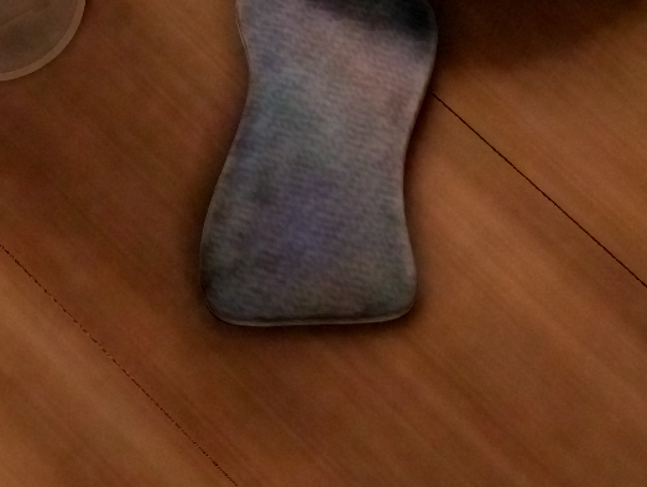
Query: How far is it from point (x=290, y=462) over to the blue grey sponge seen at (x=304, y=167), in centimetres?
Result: about 9.9 centimeters
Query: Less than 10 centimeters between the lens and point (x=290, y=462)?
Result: no
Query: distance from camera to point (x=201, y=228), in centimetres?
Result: about 32.9 centimeters
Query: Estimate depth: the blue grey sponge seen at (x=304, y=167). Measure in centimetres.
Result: about 31.3 centimeters
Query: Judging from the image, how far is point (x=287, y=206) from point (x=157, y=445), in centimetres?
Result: about 9.1 centimeters
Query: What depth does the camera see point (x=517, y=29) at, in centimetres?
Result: about 34.2 centimeters
